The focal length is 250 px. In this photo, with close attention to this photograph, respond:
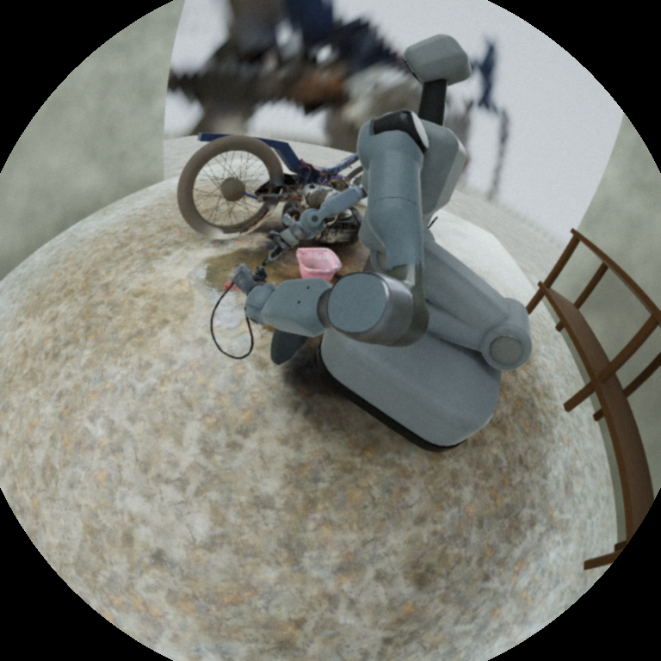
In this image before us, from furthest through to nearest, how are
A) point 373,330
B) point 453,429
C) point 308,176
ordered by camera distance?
point 308,176
point 453,429
point 373,330

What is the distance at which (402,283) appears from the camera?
1.007 feet

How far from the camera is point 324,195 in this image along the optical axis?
126.9 centimetres

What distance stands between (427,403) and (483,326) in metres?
0.257

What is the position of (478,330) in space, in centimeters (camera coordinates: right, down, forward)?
(40.5, 0.1, 61.1)

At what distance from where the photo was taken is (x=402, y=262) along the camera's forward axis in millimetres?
322

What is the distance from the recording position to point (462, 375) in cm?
62.4

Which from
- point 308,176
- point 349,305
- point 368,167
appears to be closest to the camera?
point 349,305

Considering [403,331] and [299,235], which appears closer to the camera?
[403,331]

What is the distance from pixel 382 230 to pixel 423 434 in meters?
0.568

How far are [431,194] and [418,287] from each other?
0.984 feet

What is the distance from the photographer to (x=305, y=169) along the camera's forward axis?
115.9 cm

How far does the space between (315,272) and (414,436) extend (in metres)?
0.785

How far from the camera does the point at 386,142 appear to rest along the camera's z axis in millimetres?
326

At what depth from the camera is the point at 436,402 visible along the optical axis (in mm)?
575

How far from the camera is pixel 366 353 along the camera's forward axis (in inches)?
25.09

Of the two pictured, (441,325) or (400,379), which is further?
(441,325)

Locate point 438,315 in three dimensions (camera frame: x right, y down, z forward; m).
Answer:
(0.304, -0.042, 0.666)

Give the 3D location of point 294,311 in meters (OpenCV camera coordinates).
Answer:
(-0.060, -0.031, 0.423)

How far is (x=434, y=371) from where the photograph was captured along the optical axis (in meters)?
0.617

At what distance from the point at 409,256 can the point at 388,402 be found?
1.489 ft

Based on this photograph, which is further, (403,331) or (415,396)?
(415,396)

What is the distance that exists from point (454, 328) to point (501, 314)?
14.1 centimetres
